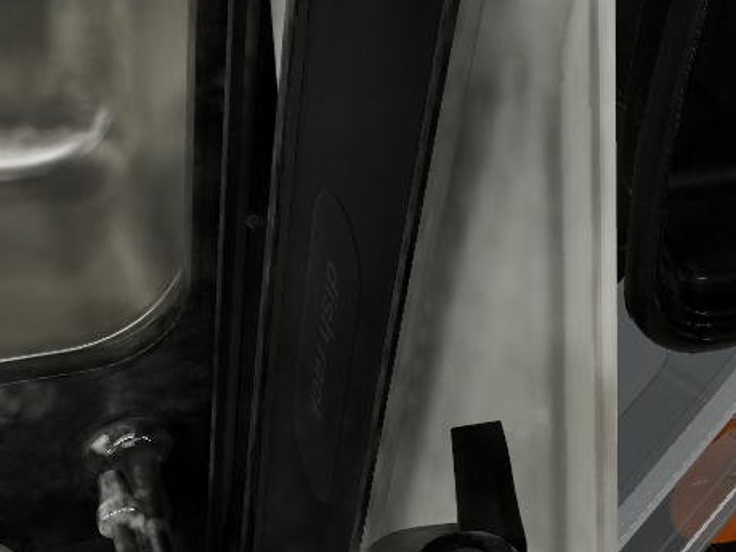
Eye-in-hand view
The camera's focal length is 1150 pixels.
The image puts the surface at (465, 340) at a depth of 29 cm.
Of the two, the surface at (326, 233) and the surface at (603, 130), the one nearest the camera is the surface at (603, 130).
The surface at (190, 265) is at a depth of 46 cm.
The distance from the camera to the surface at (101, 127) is 55 cm.
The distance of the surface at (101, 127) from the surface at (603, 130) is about 40 cm.
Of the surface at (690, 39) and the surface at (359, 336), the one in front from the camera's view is the surface at (690, 39).
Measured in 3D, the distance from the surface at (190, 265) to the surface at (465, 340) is 20 cm.
